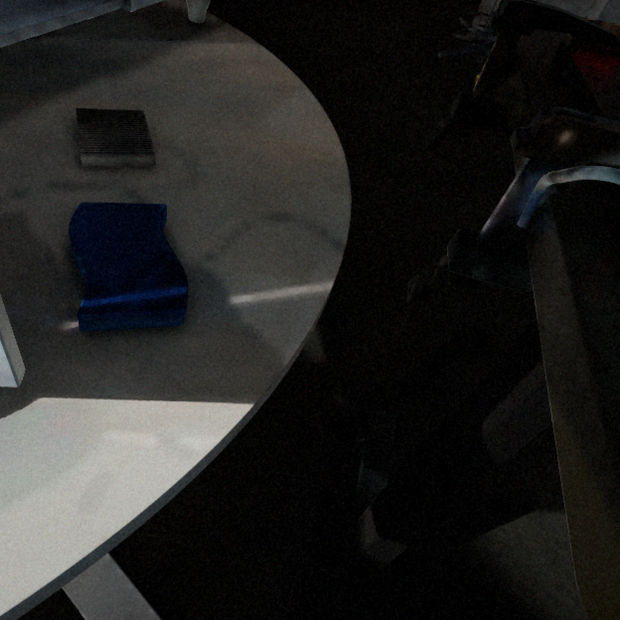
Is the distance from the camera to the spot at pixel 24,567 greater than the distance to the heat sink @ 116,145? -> No
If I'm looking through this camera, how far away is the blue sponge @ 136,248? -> Depth: 12.8 inches.
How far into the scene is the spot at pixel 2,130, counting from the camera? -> The spot at pixel 2,130 sits about 16.0 inches away.
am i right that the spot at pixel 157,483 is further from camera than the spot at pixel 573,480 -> Yes
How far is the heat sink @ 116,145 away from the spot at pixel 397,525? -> About 23.7 inches, straight-line.
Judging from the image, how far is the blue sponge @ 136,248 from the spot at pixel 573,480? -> Around 11.1 inches, point to point.
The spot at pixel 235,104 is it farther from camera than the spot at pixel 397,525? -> No
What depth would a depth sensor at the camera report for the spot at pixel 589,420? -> I'd say 6.0 inches.
